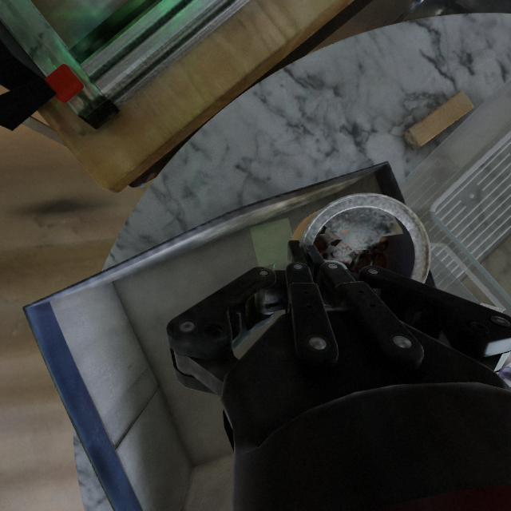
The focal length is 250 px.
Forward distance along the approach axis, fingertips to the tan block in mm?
about 167 millimetres
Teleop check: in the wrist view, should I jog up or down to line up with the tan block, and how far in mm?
up by 88 millimetres
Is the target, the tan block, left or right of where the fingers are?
right
